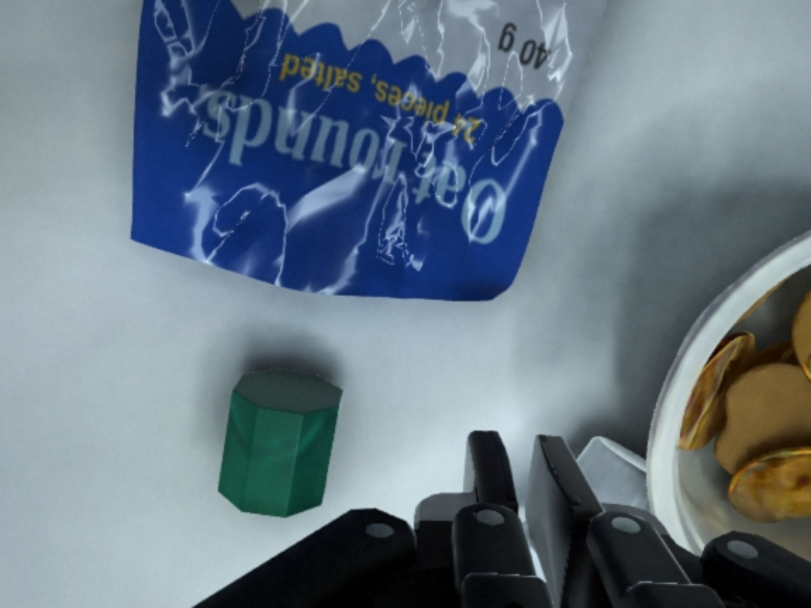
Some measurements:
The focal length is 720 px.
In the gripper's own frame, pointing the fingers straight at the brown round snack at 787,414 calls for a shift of 11.5 cm to the right and 2.4 cm down.
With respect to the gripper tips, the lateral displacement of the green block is 6.7 cm to the left.
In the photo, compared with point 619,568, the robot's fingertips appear higher.
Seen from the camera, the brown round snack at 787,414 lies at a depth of 26.2 cm.
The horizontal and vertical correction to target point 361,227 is 3.9 cm to the left and 4.7 cm up.
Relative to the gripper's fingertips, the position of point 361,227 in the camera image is higher.
